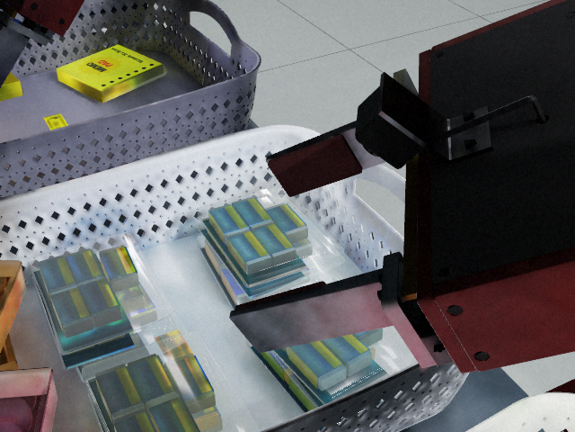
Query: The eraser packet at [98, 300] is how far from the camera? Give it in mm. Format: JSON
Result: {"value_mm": 518}
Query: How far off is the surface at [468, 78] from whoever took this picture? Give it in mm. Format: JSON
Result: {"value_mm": 349}
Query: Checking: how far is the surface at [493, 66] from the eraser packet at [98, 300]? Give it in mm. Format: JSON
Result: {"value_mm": 294}
